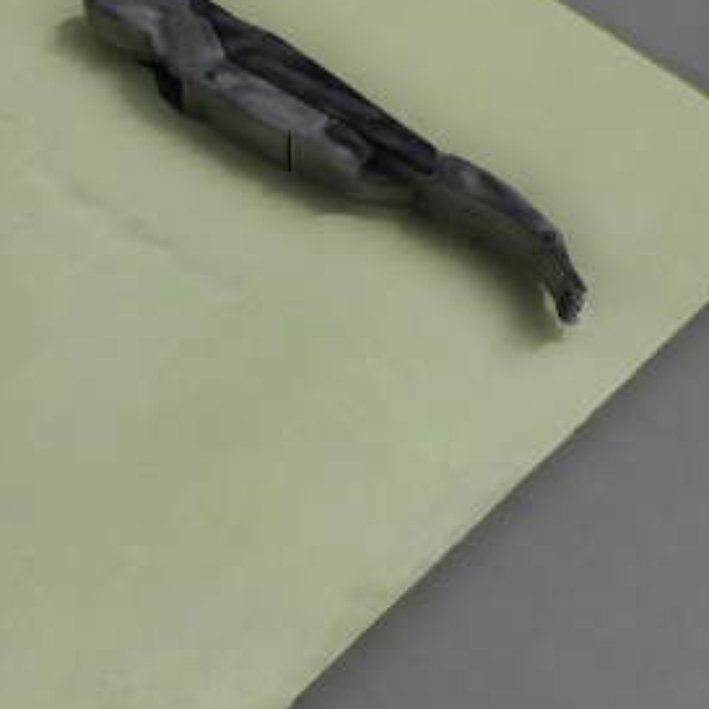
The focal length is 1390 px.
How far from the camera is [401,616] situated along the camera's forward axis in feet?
0.716

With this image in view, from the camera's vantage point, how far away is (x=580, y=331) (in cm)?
24.6

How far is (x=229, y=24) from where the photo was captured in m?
0.267

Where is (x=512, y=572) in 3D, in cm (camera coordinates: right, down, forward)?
(2.5, 3.4, 22.3)

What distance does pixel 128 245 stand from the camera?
0.827 ft

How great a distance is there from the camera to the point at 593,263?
25.4 cm

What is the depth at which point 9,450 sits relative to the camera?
22.8 cm

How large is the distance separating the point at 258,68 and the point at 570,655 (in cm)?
12.1

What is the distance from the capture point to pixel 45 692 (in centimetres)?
20.7

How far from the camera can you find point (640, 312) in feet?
0.816

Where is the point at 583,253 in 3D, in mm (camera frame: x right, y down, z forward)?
(42, -19, 255)

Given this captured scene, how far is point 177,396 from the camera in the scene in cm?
23.5

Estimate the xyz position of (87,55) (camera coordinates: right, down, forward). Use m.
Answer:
(-0.055, -0.061, 0.278)
